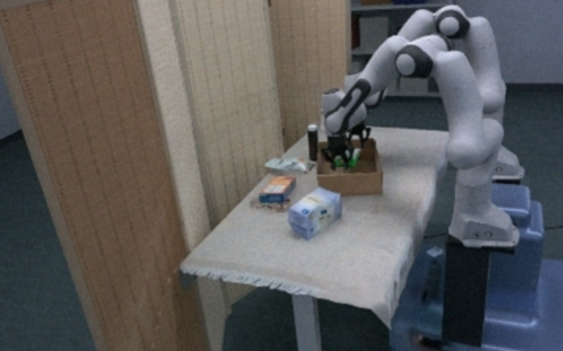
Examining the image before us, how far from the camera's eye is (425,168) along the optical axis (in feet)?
7.654

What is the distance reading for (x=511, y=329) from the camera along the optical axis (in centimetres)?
202.2

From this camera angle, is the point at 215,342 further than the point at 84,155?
Yes

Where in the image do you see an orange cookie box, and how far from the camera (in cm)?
(279,189), 215.9 cm

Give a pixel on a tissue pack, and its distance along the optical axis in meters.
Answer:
(309, 216), 1.889 meters

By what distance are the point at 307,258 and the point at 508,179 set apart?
926mm

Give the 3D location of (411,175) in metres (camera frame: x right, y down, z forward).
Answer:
(0.557, 0.000, 2.290)

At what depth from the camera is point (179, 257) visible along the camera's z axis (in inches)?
74.06

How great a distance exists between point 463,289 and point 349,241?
43.6cm

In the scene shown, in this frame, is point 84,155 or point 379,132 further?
point 379,132

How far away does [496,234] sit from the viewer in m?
1.748

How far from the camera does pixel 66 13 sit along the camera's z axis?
4.381 feet

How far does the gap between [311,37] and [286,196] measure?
1.079 m

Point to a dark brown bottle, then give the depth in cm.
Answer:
(313, 136), 245.7 cm

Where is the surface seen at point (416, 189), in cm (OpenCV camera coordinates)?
(55.0, 5.9, 217.0)

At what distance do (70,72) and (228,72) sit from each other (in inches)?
39.87

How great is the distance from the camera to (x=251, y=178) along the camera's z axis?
2.572 meters

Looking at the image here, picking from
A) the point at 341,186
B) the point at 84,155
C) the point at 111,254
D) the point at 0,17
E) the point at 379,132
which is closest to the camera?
the point at 0,17

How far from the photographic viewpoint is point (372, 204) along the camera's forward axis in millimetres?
2098

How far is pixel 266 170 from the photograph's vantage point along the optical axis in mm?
2629
